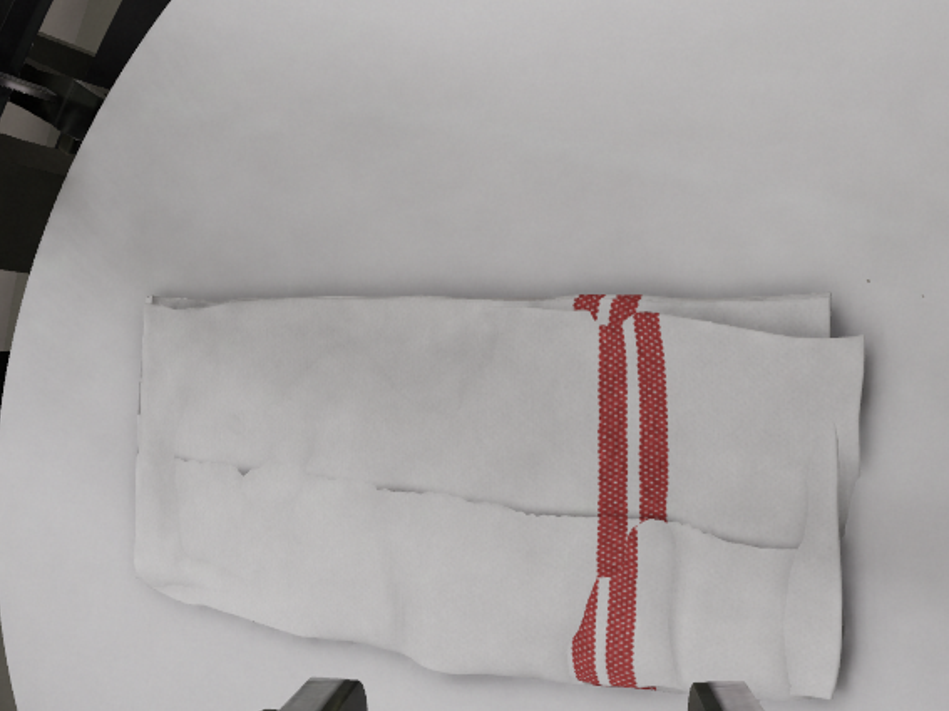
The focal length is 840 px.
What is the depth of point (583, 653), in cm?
28.6
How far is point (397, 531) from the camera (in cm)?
31.7
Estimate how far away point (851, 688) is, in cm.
25.8
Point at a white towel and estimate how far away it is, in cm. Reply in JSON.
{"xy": [697, 462], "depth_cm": 27.6}
